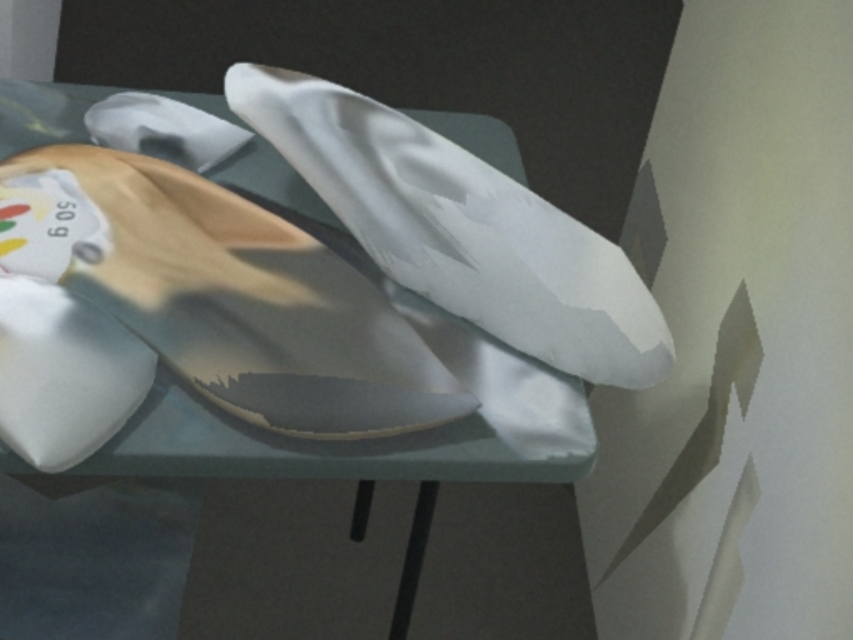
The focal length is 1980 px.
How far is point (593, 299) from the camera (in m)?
2.442
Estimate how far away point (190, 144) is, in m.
2.623
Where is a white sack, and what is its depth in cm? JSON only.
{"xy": [518, 237], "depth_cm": 241.5}
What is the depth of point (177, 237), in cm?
243.0
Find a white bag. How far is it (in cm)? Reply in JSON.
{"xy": [34, 350], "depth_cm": 222.0}
